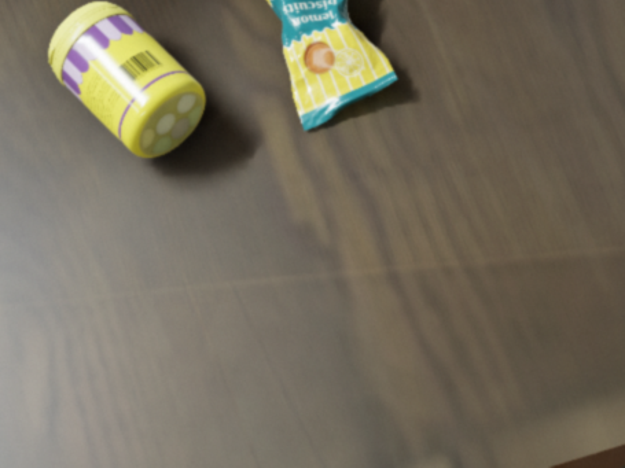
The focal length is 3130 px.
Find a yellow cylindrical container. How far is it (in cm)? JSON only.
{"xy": [142, 118], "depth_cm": 185.4}
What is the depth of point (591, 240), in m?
1.818
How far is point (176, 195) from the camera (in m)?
1.880
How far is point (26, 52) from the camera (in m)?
1.957
